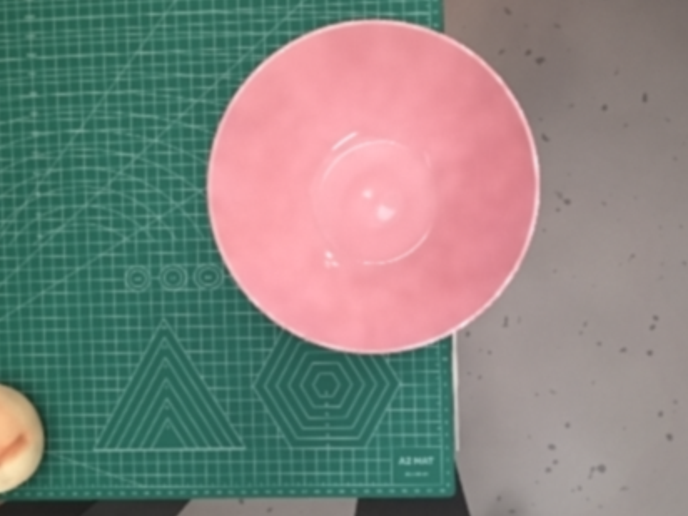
In the real scene, the pink bowl located at column 374, row 207 and the point at column 60, row 199 are separated by 10.0 in, point to point.
Seen from the camera, the pink bowl located at column 374, row 207 lies at a depth of 16.1 in.
The range from the camera to the point at column 550, row 336 is 45.2 in.
